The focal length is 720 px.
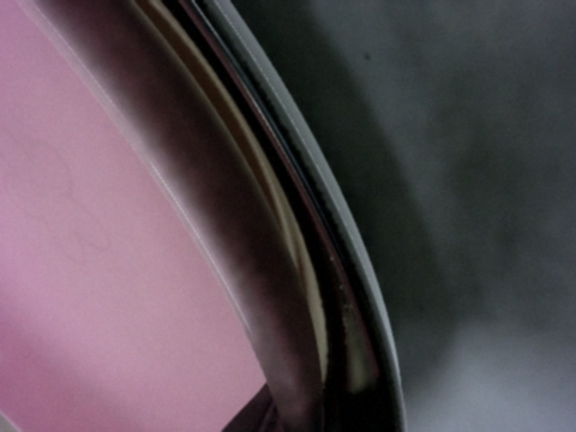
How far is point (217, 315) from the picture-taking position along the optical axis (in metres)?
0.163

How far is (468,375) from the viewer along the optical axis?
0.152 meters

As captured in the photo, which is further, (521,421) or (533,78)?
(521,421)

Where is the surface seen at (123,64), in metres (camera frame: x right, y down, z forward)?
(-0.021, -0.020, 0.095)

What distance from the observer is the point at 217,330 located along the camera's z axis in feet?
0.550

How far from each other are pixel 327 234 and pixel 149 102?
0.095ft

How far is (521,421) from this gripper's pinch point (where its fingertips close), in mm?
48

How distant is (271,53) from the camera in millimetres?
134

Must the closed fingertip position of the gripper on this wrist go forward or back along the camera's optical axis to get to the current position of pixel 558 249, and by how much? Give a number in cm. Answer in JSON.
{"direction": "back", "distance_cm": 2.4}

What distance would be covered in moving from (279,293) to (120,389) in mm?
138

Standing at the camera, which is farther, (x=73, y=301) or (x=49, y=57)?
(x=73, y=301)

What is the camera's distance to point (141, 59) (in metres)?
0.099

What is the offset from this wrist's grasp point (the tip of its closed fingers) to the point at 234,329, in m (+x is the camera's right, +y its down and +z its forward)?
(-0.016, -0.007, 0.020)

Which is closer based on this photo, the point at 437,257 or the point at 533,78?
the point at 533,78

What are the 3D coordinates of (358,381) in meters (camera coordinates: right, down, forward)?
(0.013, 0.031, 0.136)

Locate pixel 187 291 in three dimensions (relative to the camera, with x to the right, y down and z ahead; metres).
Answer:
(-0.023, 0.017, 0.166)

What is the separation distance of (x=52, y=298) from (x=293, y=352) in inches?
5.42

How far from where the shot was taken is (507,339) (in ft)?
0.452

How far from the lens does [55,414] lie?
243 millimetres

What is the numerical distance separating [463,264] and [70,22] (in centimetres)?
8.1

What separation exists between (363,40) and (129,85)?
0.043 meters

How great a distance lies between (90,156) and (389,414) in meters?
0.087

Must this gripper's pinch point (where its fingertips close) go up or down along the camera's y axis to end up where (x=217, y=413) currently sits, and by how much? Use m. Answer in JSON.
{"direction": "down", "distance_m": 0.021}

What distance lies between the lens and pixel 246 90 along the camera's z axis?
0.288ft

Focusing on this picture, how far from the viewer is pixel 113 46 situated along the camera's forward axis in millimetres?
96

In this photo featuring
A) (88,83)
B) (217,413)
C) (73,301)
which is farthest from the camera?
(73,301)

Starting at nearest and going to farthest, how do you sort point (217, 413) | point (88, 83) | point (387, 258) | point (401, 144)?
point (88, 83), point (401, 144), point (387, 258), point (217, 413)
